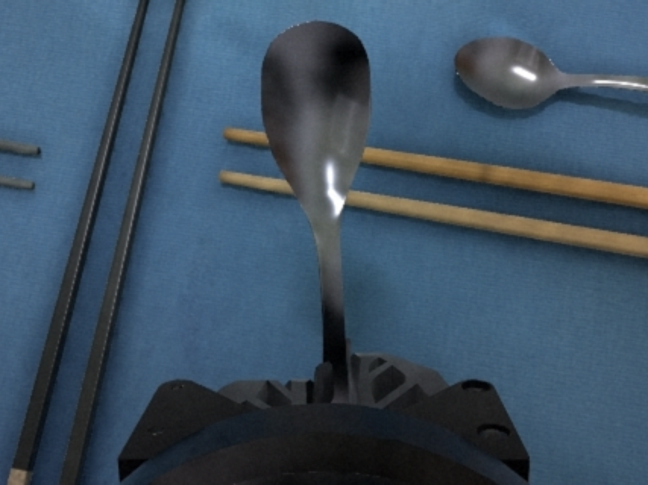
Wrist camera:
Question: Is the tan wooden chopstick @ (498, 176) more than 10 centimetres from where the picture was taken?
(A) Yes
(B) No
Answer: (A) Yes

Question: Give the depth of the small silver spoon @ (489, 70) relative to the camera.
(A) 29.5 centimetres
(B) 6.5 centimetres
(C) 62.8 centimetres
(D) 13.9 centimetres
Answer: (A) 29.5 centimetres

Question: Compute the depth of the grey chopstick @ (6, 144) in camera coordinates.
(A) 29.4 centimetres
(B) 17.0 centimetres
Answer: (A) 29.4 centimetres

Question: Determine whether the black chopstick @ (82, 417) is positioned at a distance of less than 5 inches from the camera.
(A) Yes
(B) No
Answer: (B) No

